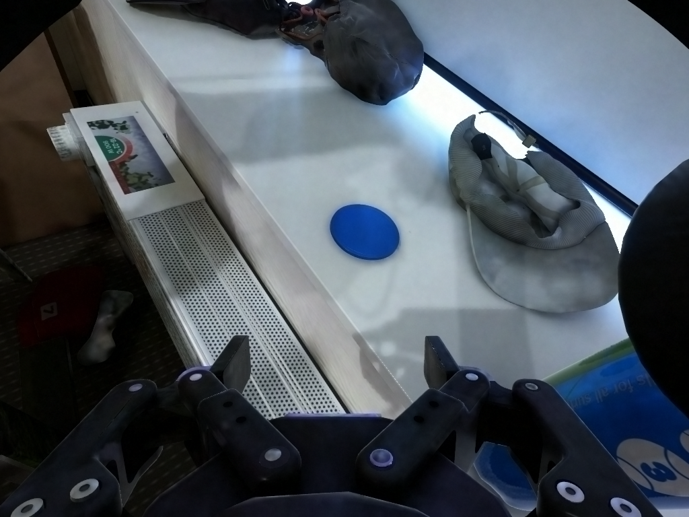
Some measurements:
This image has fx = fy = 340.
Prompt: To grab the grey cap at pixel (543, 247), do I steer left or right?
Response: Right, judging by the image.

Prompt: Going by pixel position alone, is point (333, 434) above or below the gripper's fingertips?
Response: In the camera image, point (333, 434) is below the gripper's fingertips.

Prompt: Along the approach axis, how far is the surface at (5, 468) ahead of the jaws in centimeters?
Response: 11.0 centimeters forward.

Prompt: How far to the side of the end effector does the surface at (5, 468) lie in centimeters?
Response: Should be 31.8 centimeters left.

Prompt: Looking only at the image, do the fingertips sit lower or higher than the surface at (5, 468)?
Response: In the image, the fingertips appear higher than the surface at (5, 468).

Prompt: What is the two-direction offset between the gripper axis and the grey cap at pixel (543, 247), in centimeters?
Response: It's 23.6 centimeters right and 1.3 centimeters up.

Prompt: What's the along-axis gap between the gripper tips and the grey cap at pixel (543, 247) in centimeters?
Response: 22.5 centimeters or so.

